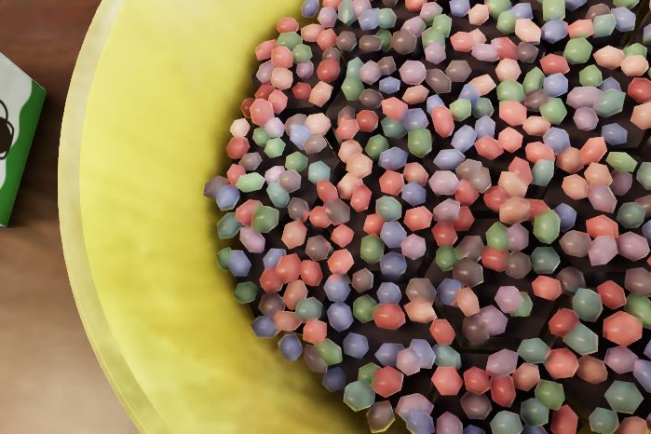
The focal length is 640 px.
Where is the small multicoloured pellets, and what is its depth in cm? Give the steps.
Location: (297, 280)
Opposite edges: (247, 302), (311, 227)
Span in pixels = √((311 − 247)² + (302 − 227)²) = 99 px
Actual span ≈ 2.3 cm
Depth = focal length × actual span / span in pixels = 640 × 2.3 / 99 = 14.9 cm
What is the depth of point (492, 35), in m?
0.160
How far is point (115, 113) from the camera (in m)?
0.144
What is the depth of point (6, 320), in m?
0.196
